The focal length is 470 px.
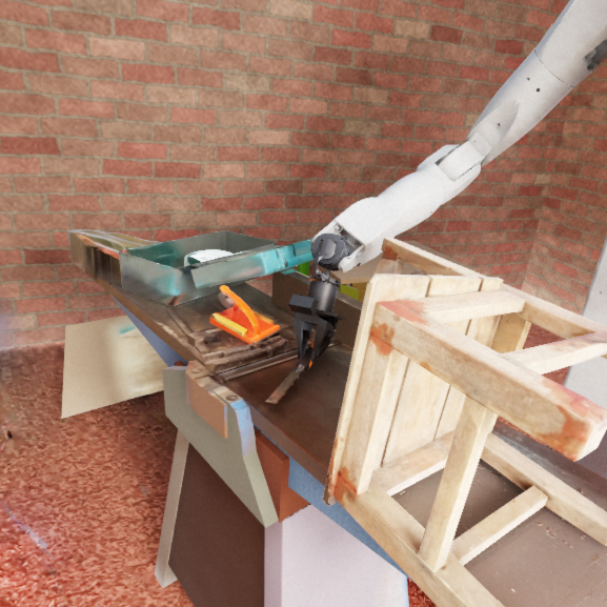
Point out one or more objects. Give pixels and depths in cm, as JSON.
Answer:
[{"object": "light brown wooden chair", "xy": [409, 427], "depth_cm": 64.1}, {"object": "teal toolbox", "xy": [166, 275], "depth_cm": 114.0}, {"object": "orange sanding block", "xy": [239, 317], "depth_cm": 105.1}]

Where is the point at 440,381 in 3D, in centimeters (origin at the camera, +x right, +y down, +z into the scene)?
(19.1, 10.8, 64.1)

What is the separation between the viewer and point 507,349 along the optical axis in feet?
2.17

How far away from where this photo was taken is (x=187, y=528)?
1.15m

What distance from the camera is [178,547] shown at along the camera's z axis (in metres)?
1.22

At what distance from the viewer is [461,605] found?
44.5 cm

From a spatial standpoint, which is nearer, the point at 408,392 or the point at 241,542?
the point at 408,392

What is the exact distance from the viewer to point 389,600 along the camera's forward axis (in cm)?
108.4

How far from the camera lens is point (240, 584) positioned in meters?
0.97

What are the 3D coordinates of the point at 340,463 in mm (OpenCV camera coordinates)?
(47, 201, 581)

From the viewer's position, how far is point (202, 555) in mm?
1105

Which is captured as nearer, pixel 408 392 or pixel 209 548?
pixel 408 392

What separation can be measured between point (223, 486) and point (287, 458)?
28.0cm

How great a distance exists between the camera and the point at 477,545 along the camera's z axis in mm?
527

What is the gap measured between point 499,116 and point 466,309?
68.9cm

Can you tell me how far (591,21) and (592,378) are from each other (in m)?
0.68

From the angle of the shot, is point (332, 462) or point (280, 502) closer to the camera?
point (332, 462)

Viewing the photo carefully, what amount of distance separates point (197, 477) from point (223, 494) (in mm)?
117
